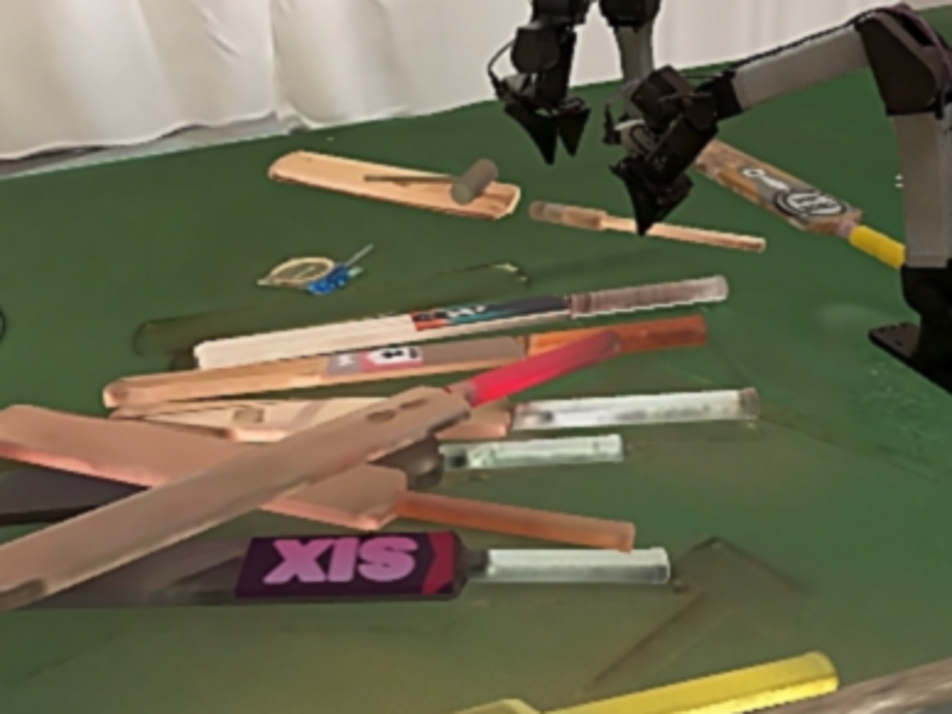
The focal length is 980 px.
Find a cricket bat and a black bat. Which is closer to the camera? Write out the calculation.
Cricket bat: at (192, 386), depth: about 134.3 cm
Black bat: at (325, 568), depth: about 101.2 cm
Depths: 101.2 < 134.3
Closer to the camera: black bat
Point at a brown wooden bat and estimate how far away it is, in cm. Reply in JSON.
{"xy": [136, 464], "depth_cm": 116.3}
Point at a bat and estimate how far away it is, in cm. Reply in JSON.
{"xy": [158, 511], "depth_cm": 101.3}
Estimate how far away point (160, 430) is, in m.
1.236
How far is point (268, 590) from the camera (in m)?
0.993
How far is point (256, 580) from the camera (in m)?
1.006
